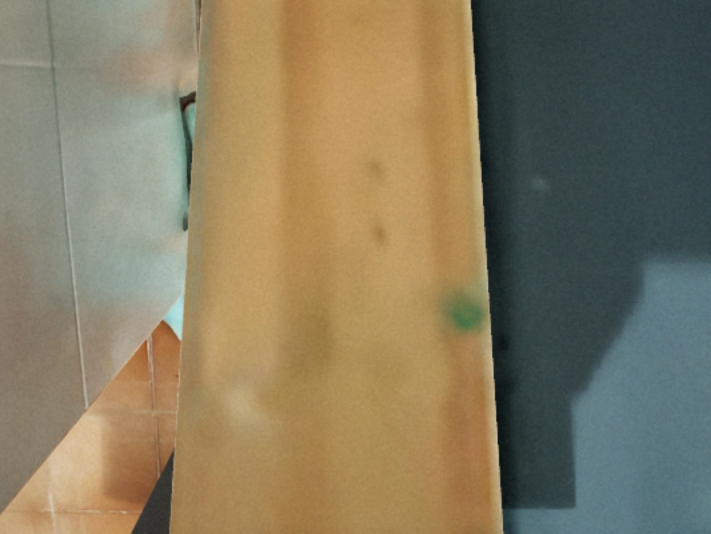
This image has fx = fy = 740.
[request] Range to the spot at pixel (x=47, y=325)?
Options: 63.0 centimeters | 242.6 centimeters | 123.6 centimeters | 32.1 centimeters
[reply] 63.0 centimeters
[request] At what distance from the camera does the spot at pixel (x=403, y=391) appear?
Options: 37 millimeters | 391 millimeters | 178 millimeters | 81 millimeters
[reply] 81 millimeters
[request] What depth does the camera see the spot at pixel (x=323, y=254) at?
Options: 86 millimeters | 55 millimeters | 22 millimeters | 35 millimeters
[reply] 86 millimeters
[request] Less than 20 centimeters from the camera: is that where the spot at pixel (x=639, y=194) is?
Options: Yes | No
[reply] Yes
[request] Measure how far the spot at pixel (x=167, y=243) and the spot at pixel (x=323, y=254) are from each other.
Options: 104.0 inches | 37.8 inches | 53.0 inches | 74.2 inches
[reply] 37.8 inches
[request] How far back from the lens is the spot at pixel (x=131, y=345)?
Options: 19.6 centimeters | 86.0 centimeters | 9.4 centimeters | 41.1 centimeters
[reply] 86.0 centimeters
